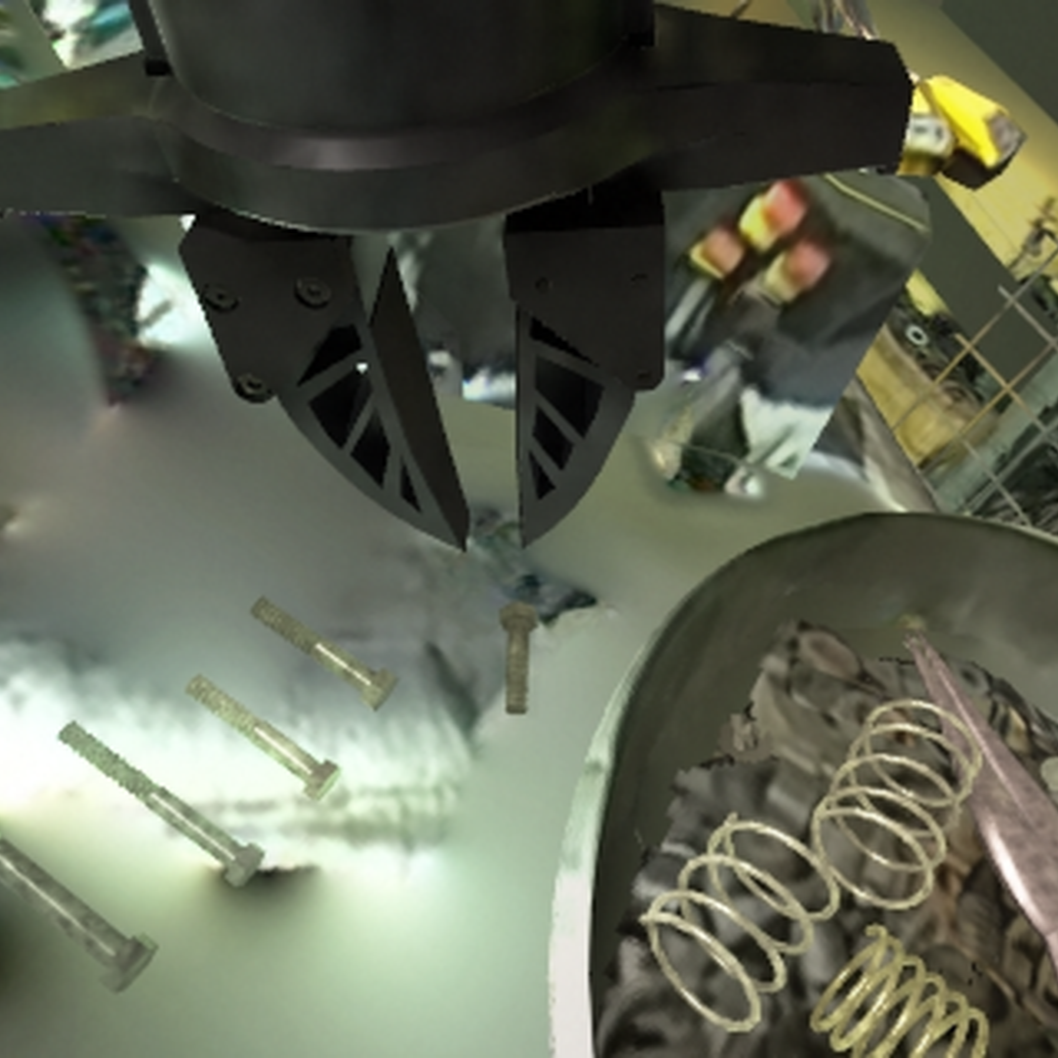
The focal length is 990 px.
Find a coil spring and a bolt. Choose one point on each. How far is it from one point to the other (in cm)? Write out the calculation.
Coil spring: at (682, 881), depth ≈ 18.0 cm
Bolt: at (520, 613), depth ≈ 24.8 cm
Offset in the image plane ≈ 5.4 cm
Depth offset = 24.8 − 18.0 = 6.8 cm
Straight-line distance = √(offset in the image plane² + depth offset²) = √(5.4² + 6.8²) = 8.7 cm
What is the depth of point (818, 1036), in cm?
18.1
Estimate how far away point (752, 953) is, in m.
0.185
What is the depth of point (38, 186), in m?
0.158
